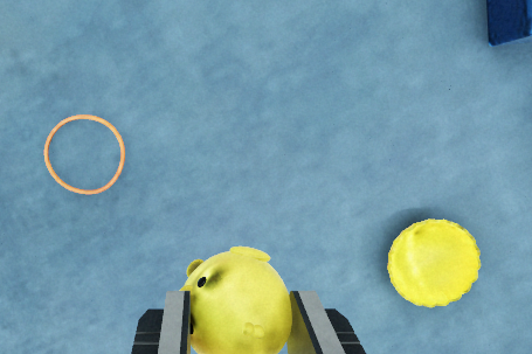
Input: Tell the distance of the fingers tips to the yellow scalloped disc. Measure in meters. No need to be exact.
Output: ~0.18 m
